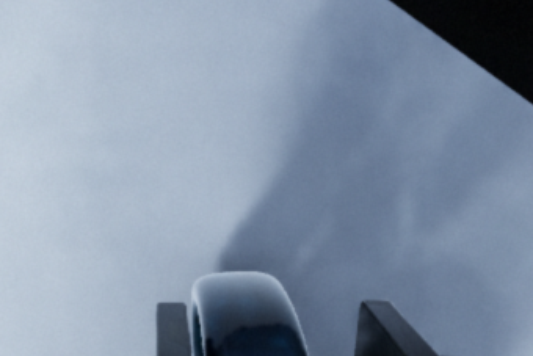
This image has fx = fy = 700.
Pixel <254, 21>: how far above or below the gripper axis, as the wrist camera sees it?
0.073 metres up
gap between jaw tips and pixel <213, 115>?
0.076 metres
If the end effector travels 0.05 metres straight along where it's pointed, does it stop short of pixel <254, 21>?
yes
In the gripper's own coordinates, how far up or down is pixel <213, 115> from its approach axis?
0.046 metres up
